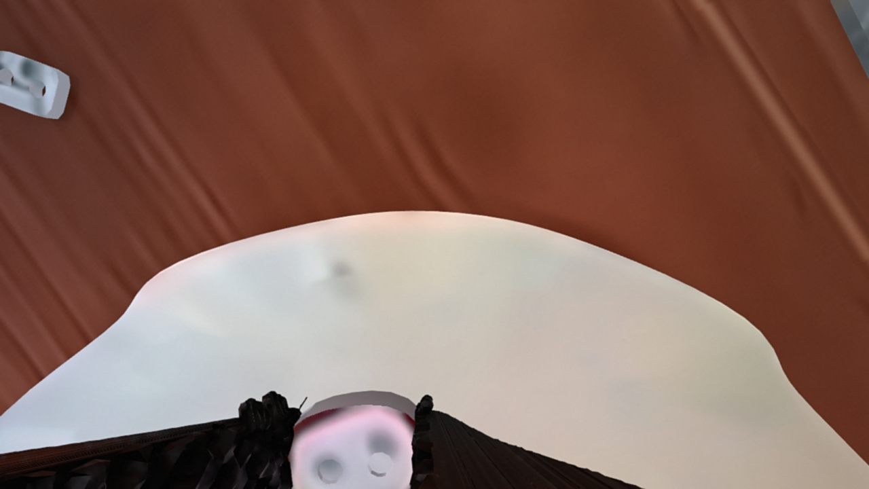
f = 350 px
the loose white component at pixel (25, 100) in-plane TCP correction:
8.7 cm to the left and 7.2 cm up.
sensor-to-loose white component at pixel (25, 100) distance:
8.7 cm.
